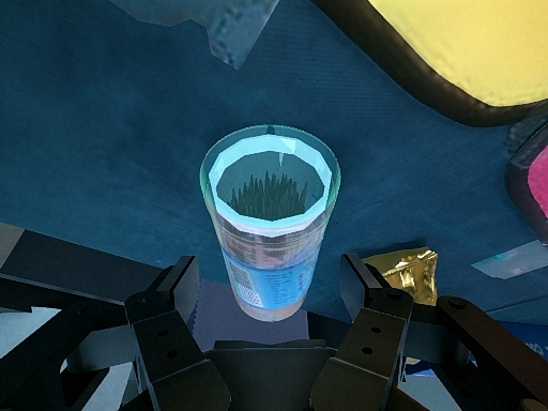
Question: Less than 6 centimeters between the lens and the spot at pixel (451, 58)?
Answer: no

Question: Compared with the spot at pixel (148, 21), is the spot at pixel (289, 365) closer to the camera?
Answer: yes

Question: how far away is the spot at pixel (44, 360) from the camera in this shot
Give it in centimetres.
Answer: 7.4 centimeters

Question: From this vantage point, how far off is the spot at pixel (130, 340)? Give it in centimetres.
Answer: 9.8 centimeters

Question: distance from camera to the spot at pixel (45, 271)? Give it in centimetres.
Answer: 27.0 centimeters

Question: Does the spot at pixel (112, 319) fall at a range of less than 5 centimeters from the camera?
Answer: no

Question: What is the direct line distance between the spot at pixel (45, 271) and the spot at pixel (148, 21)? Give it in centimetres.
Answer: 26.6 centimeters

